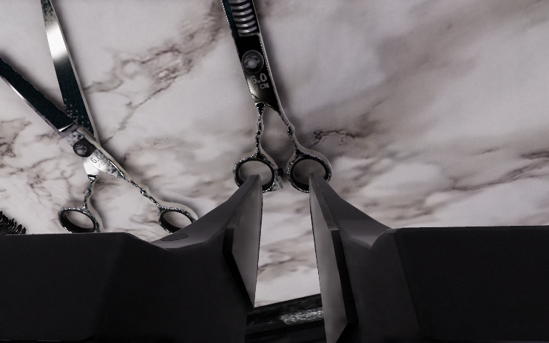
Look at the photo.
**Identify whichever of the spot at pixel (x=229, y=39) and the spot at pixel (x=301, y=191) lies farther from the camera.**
the spot at pixel (x=301, y=191)

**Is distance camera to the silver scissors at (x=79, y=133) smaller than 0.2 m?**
yes

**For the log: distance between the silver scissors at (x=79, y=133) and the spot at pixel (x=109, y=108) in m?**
roughly 0.021 m

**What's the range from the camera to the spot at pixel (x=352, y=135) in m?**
roughly 0.158 m

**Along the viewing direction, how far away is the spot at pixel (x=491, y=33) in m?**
roughly 0.127 m

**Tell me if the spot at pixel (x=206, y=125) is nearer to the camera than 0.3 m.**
yes

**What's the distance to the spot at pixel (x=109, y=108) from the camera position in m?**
roughly 0.154 m

